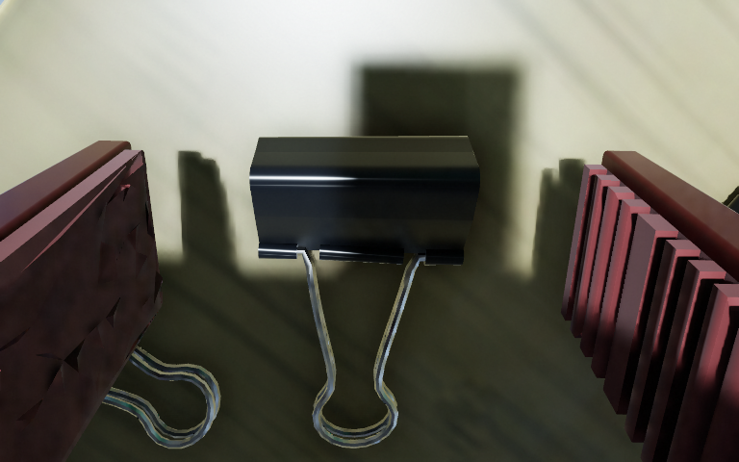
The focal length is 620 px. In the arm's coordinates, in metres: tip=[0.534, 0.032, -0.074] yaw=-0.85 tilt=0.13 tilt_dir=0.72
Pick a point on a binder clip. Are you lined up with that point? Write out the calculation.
Binder clip: pixel (362, 202)
Going straight down, the gripper lands at: (366, 207)
Error right in the image ~ -0.002 m
Error up in the image ~ 0.001 m
Image right, in the arm's axes = (cos(yaw), sin(yaw)) = (cos(-0.85), sin(-0.85)) = (0.660, -0.751)
Image up, in the arm's axes = (-sin(yaw), cos(yaw)) = (0.751, 0.660)
Move = error right * image right + error up * image up = -0.002 * (0.660, -0.751) + 0.001 * (0.751, 0.660) = (-0.001, 0.002) m
Goal = tip + move = (0.534, 0.032) + (-0.001, 0.002) = (0.533, 0.034) m
Distance to move = sqrt((-0.001)**2 + 0.002**2) = 0.002 m
Lined up (within 0.02 m)? 0.002 < 0.02, so yes
